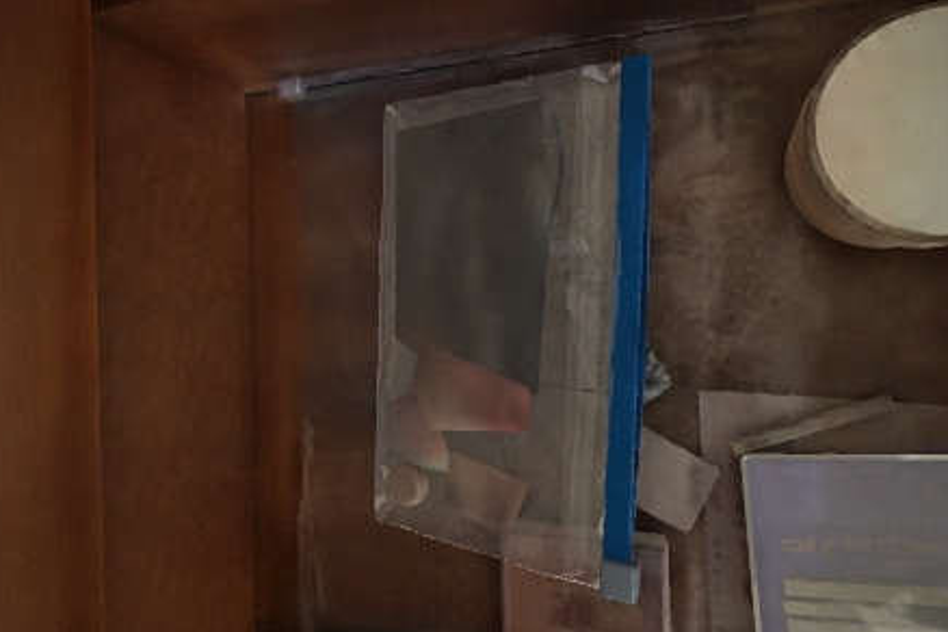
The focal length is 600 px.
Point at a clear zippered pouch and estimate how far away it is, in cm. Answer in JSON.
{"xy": [518, 375], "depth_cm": 23.6}
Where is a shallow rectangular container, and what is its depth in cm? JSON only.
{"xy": [847, 546], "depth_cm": 21.6}
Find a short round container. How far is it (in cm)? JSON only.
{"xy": [834, 211], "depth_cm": 18.3}
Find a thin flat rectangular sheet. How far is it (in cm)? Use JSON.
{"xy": [745, 412], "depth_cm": 23.3}
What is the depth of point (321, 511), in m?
0.304
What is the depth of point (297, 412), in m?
0.308
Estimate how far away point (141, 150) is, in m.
0.251
